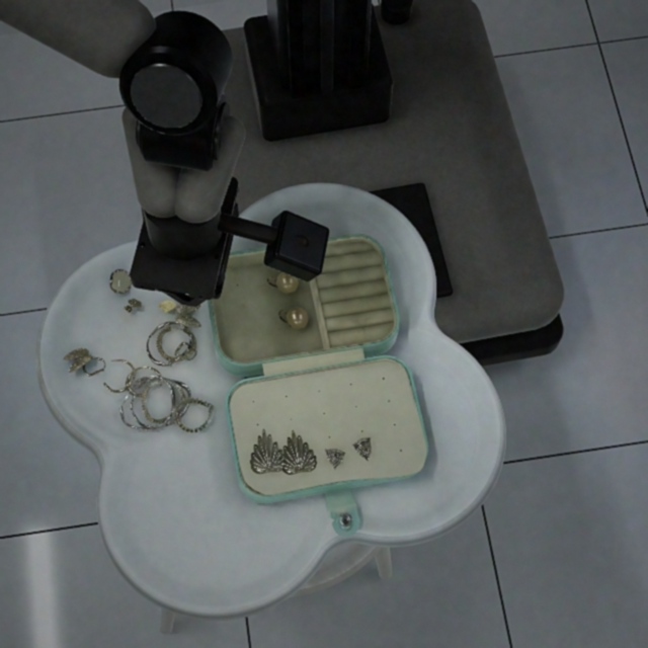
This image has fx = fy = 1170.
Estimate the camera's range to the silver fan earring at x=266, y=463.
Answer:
Its depth is about 95.2 cm.
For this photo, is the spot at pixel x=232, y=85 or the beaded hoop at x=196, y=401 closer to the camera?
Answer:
The closer one is the beaded hoop at x=196, y=401.
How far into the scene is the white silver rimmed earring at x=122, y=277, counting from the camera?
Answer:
I'd estimate 103.4 cm.
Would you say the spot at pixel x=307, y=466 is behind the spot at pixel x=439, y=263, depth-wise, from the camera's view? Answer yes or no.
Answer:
No.
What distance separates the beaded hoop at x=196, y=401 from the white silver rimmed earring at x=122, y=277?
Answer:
Best guess: 13.4 cm.
